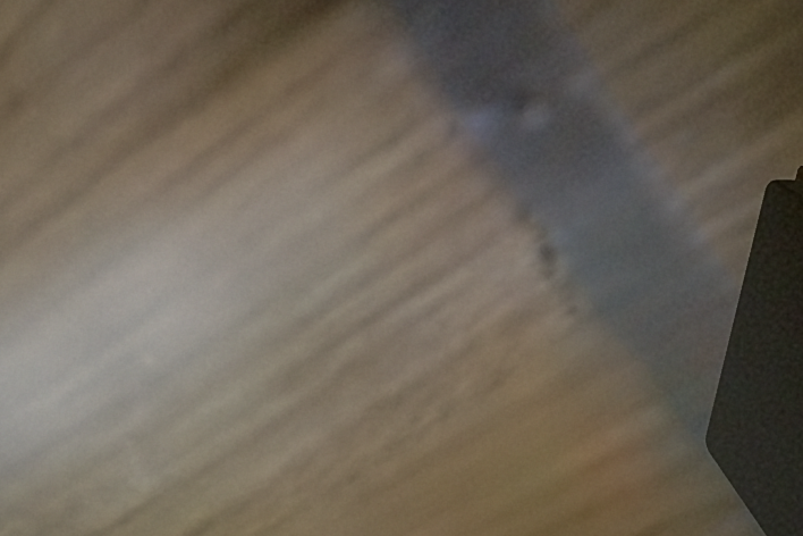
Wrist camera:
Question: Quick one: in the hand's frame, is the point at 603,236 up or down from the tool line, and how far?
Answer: Down by 17mm.

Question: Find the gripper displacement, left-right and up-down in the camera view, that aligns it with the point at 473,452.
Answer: Right by 25mm, down by 53mm.

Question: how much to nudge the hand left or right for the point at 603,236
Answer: Right by 44mm.

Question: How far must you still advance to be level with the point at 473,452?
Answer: 50mm.

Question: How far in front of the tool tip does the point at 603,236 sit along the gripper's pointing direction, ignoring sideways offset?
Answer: 54mm.

